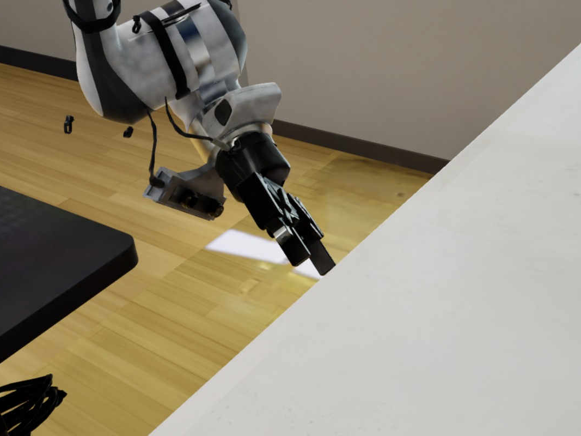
(1) Is the surface at (526, 435) farther from the camera than the surface at (358, 337)? Yes or no?
Solution: No
(2) what's the real distance the surface at (59, 350) to the surface at (358, 337)
Solution: About 1.51 m
(3) How far away from the viewer does the surface at (59, 350) sit?
Solution: About 1.88 m
